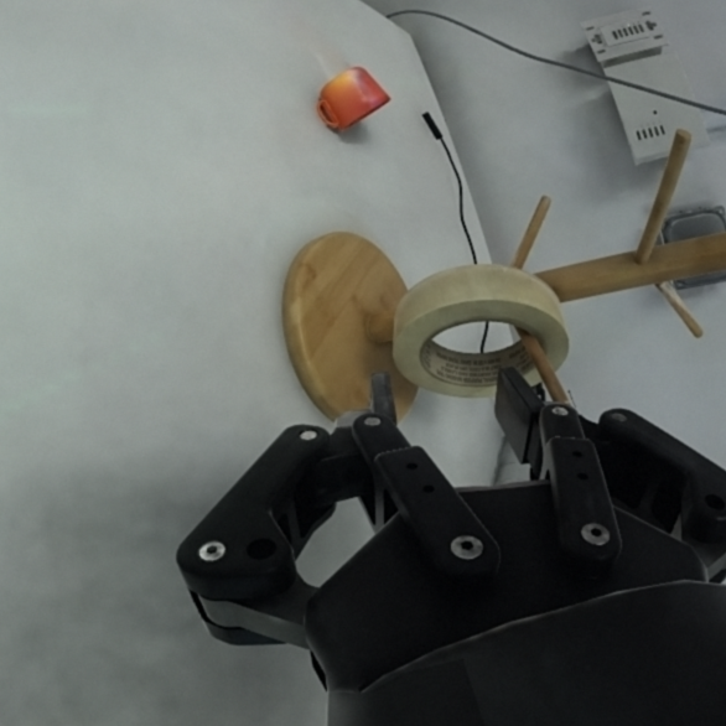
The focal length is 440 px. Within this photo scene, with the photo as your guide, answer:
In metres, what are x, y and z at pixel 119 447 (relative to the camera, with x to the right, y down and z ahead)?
(-0.117, 0.040, 0.187)

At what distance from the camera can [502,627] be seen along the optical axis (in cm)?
4.1

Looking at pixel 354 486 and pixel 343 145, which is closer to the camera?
pixel 354 486

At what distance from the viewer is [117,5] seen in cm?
19.6

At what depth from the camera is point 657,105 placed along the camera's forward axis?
41.6cm

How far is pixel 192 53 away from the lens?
24.9 cm

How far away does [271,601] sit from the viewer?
7.5 centimetres

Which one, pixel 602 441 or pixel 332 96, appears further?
pixel 332 96

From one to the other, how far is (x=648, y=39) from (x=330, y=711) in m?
0.71

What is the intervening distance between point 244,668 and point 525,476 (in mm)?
397

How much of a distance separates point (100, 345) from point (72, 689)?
0.553 feet

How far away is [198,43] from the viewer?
0.25m

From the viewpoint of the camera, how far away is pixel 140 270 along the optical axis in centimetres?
21.0

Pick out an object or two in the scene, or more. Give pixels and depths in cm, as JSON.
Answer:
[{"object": "red orange cup", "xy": [362, 97], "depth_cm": 34.3}, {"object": "roll tape", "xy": [414, 347], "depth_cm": 27.1}]

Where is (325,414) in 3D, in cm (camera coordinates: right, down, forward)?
(-2.6, 3.6, 30.5)

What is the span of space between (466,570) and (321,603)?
26 mm

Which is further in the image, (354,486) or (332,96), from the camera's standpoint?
(332,96)

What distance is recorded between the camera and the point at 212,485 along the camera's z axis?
8.89 inches
